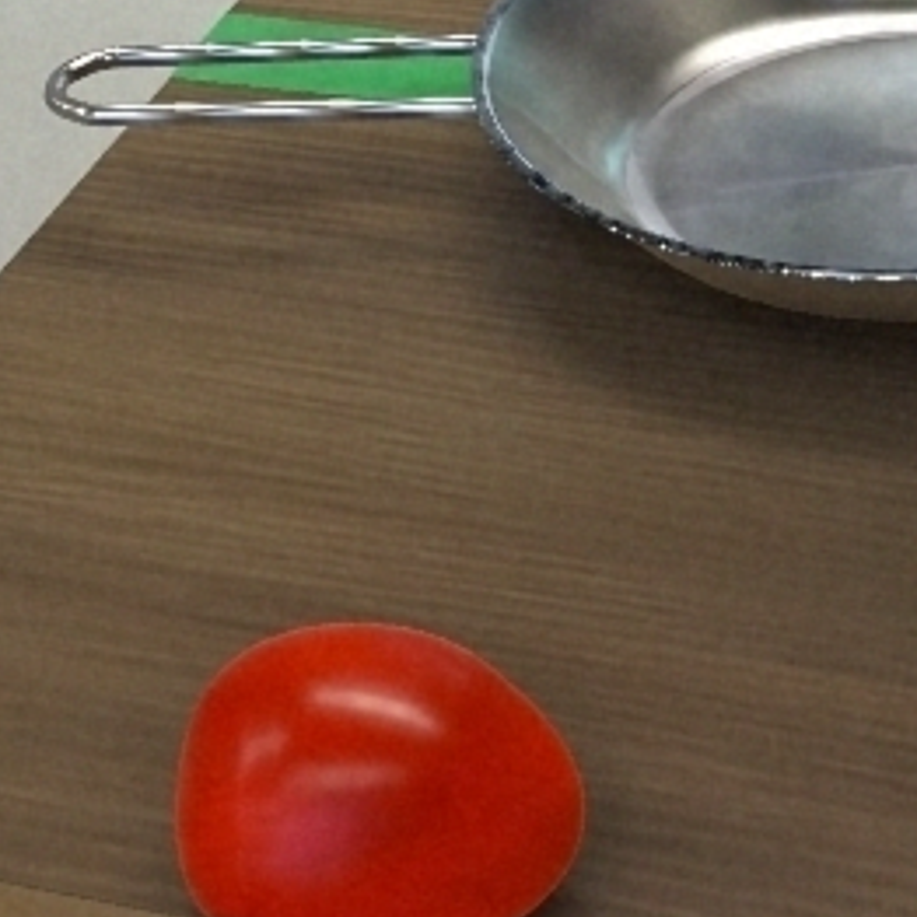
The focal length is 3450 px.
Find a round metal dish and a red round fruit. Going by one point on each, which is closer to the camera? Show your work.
Round metal dish: at (803, 99), depth: about 57.4 cm
Red round fruit: at (442, 824), depth: about 38.9 cm
Comparison: 38.9 < 57.4
Closer to the camera: red round fruit
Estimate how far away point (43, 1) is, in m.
2.166
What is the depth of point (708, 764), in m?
0.434
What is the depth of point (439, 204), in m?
0.556
